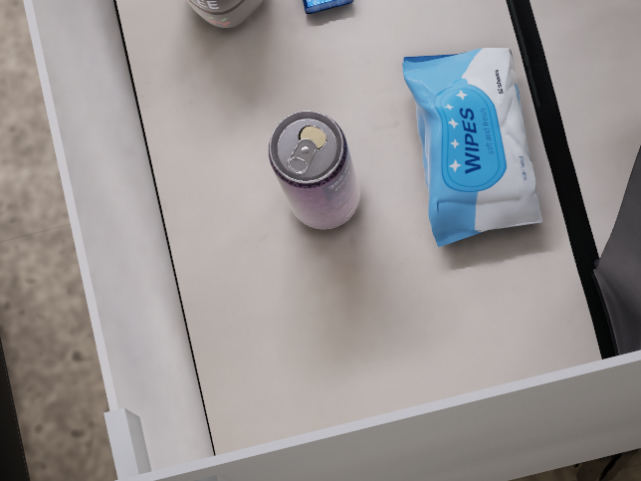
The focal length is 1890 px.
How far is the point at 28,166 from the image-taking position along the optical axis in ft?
7.69

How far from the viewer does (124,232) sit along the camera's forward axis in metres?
1.26

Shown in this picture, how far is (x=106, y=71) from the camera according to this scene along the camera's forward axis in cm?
137.4

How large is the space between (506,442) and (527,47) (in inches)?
14.29

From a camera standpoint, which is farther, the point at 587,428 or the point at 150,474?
the point at 587,428

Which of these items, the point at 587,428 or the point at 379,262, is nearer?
the point at 587,428

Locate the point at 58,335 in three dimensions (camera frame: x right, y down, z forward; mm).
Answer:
(-318, 115, 2297)

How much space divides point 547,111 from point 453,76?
91 millimetres

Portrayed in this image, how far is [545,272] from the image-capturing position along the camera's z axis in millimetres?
1453

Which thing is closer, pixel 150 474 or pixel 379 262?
pixel 150 474

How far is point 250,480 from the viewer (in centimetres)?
111.6

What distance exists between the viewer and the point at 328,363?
4.769ft

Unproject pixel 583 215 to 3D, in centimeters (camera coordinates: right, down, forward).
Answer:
(20.3, -1.9, 145.9)

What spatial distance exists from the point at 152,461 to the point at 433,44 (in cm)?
49.8

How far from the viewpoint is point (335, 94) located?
1.50m

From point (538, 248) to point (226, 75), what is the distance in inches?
11.16

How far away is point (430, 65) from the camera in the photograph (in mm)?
1458

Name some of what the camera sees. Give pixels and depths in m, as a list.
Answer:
- purple drink can (314, 175): 1.328 m
